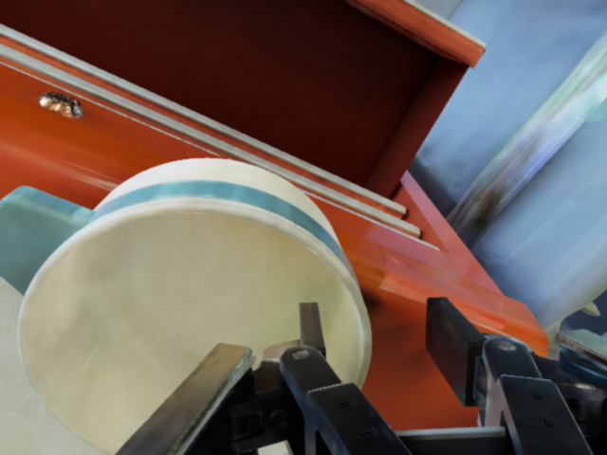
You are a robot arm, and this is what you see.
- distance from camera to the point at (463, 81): 0.825m.
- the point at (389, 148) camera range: 0.505m.
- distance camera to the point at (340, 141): 0.508m.
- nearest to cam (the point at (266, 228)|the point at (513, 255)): The point at (266, 228).
